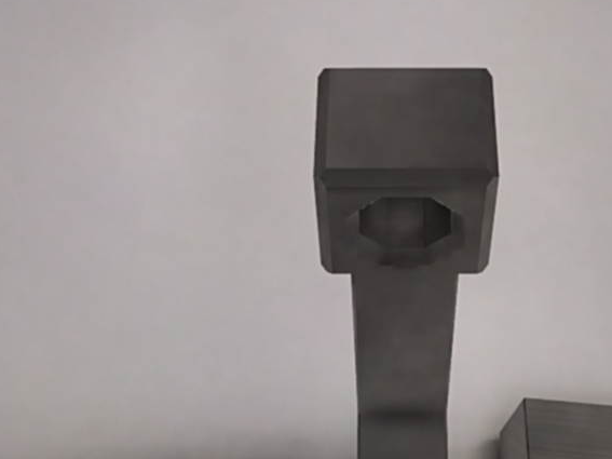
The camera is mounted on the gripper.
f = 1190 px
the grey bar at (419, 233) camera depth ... 0.10 m
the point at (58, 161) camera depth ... 0.26 m
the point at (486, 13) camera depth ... 0.31 m
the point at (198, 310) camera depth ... 0.25 m
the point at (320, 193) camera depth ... 0.09 m
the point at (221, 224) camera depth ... 0.26 m
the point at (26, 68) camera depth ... 0.27 m
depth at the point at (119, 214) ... 0.26 m
